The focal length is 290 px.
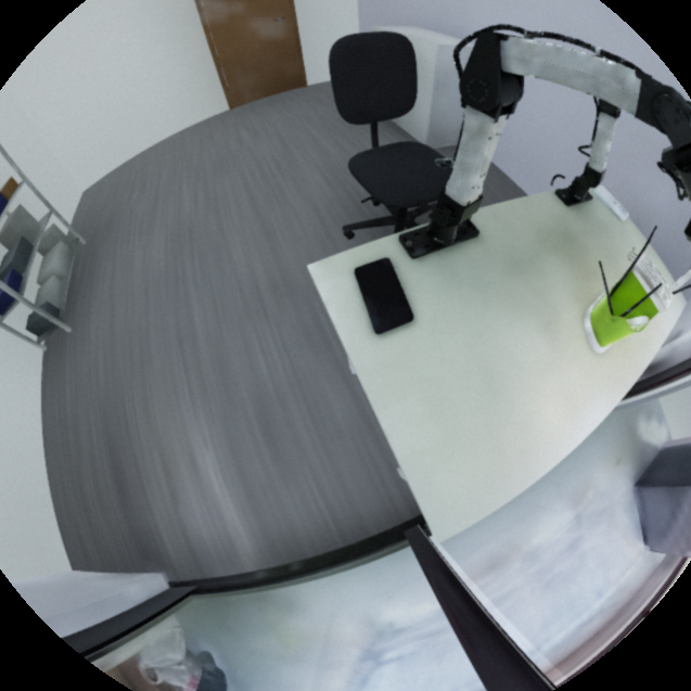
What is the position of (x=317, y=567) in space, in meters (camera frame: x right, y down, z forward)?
(-0.109, 0.891, 0.911)

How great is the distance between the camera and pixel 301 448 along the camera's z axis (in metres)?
1.163

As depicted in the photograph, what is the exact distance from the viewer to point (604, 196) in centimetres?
64.7

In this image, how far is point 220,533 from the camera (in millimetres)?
1032

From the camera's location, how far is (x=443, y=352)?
1.710 ft

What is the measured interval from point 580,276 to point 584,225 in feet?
0.782

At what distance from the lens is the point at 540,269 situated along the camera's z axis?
57.3 centimetres

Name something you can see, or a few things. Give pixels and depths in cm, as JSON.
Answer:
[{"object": "black phone", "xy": [386, 306], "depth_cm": 55.1}]

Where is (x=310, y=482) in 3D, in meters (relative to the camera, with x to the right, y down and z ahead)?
(-0.143, 0.574, 1.110)

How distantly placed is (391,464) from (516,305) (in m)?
0.835

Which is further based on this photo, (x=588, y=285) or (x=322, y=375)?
(x=322, y=375)

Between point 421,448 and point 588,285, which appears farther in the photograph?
point 588,285

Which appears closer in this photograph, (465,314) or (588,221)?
(465,314)

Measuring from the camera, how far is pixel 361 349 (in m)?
0.533

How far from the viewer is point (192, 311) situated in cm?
143.1

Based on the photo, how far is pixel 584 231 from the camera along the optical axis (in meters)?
0.613

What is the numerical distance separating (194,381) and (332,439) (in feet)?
2.413

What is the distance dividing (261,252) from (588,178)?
5.182ft
